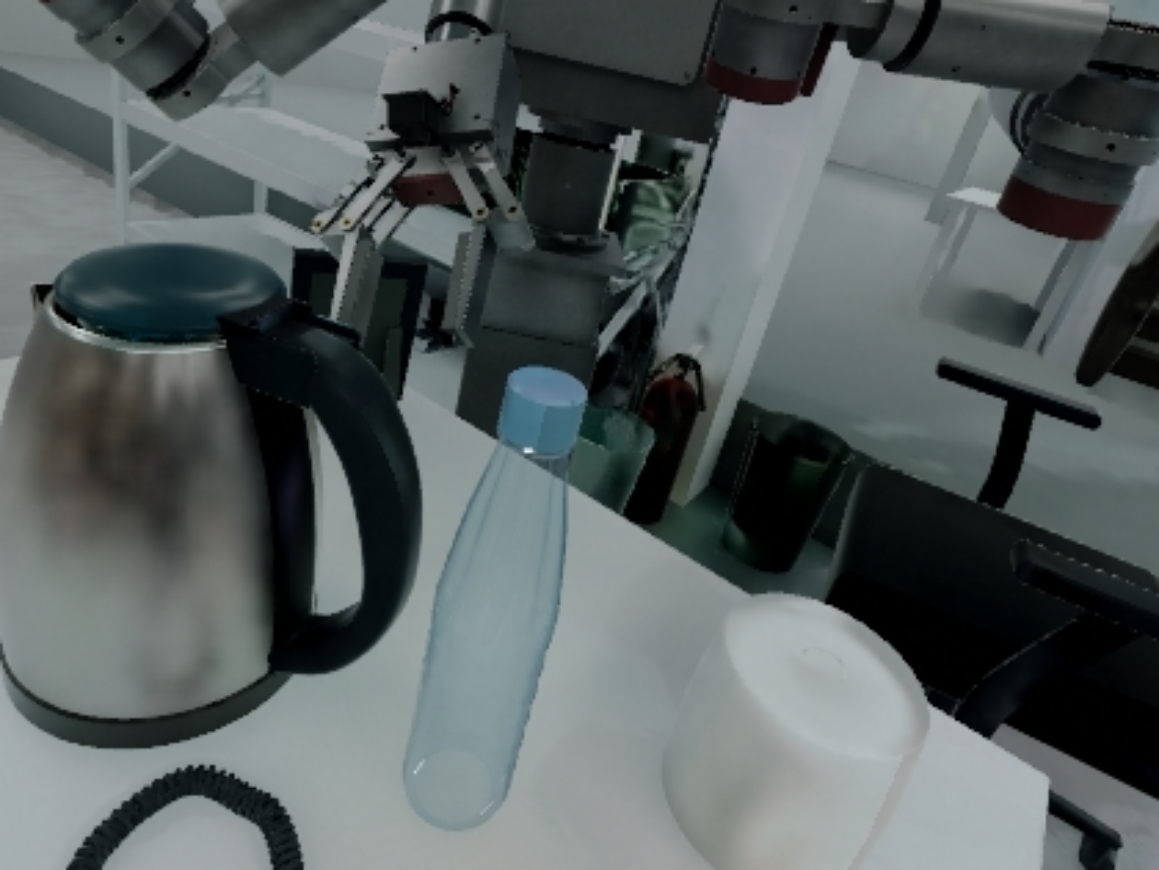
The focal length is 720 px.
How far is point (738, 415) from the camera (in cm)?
211.6
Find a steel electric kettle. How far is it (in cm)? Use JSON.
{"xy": [150, 537], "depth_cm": 30.2}
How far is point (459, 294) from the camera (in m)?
0.381
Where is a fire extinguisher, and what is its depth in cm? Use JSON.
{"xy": [674, 412], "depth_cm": 182.3}
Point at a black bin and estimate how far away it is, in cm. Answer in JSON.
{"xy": [763, 534], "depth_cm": 183.6}
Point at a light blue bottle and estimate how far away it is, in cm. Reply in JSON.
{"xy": [442, 760], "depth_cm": 32.2}
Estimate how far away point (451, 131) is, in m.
0.423
